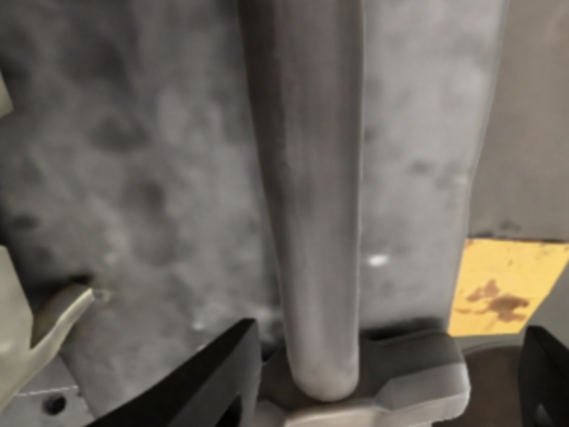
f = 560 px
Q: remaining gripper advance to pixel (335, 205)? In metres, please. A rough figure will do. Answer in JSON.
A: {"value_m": 0.06}
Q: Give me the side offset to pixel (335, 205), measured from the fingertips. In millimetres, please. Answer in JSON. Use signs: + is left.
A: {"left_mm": 17}
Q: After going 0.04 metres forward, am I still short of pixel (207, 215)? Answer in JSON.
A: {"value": true}
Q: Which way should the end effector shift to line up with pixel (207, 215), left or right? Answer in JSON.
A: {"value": "left"}
